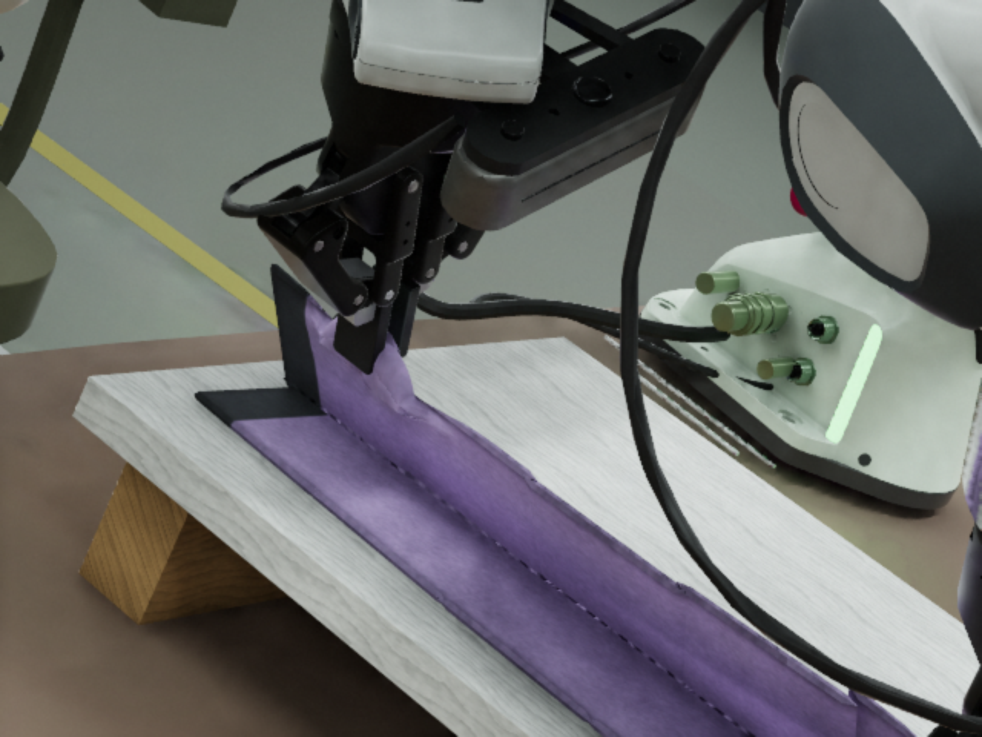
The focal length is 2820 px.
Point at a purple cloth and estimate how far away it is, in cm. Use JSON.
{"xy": [672, 679], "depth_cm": 114.8}
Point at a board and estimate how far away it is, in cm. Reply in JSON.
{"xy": [218, 510], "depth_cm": 114.4}
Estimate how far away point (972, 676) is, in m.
1.299
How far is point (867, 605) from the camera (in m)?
1.321
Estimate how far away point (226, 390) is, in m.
1.215
